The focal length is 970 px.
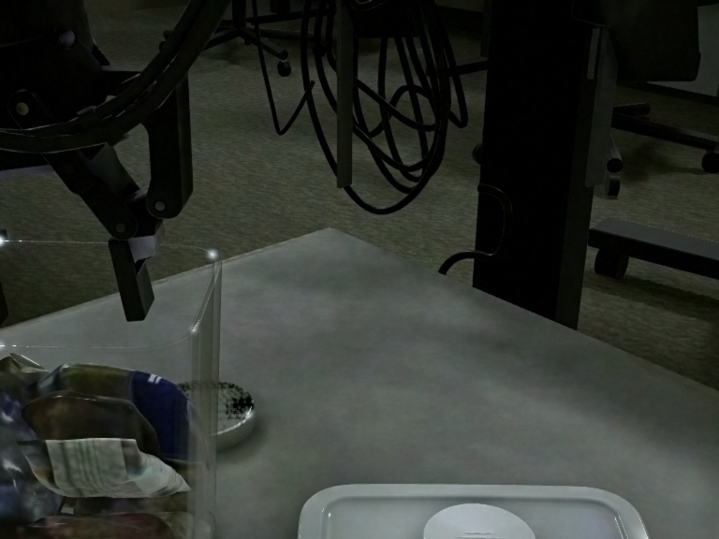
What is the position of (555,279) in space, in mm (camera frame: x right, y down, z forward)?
(179, 9, 889)

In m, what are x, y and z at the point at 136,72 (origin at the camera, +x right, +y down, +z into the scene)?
(-0.086, -0.076, 0.374)

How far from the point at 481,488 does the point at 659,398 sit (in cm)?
19.6

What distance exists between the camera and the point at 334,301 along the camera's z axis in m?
0.743

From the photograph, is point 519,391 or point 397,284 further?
point 397,284

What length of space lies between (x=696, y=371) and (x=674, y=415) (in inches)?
40.19

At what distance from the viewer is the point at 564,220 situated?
2.842ft

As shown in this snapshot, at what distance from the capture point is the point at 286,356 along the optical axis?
2.177 feet

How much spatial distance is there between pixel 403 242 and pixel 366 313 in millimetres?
1321

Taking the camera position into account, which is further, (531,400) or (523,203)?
(523,203)

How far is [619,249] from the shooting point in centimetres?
183.5

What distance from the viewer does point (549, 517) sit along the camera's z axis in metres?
0.461

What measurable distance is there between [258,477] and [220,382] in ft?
0.287

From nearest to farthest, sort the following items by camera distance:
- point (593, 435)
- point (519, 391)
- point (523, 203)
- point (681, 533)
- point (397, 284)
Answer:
point (681, 533), point (593, 435), point (519, 391), point (397, 284), point (523, 203)

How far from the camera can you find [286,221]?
214.6 cm

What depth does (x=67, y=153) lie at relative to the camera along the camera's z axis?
375 mm

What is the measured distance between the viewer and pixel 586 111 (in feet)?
2.763

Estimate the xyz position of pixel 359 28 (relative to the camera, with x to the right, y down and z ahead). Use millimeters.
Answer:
(0, -205, 827)

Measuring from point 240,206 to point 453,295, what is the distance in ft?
4.989

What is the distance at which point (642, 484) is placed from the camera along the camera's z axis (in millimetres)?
537

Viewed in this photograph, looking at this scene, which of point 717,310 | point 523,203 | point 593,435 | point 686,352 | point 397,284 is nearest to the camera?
point 593,435

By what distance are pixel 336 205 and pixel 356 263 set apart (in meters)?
1.442

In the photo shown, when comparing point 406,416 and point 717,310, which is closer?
point 406,416
